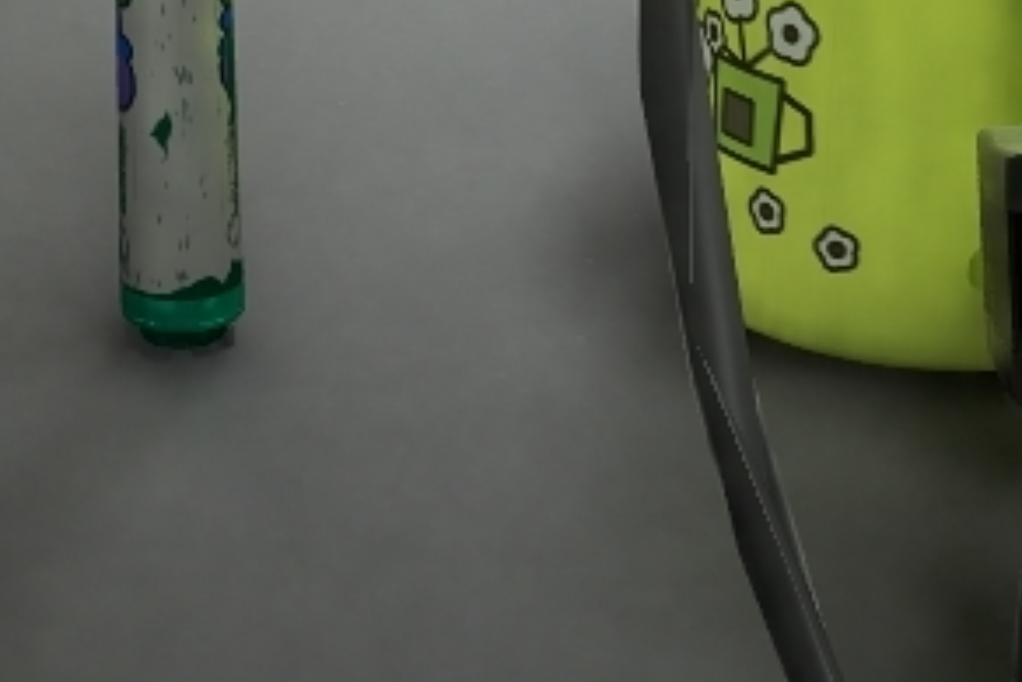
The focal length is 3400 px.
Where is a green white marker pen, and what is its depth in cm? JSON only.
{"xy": [166, 22], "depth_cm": 51.3}
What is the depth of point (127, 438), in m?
0.511
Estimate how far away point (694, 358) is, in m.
0.261
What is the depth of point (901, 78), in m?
0.507
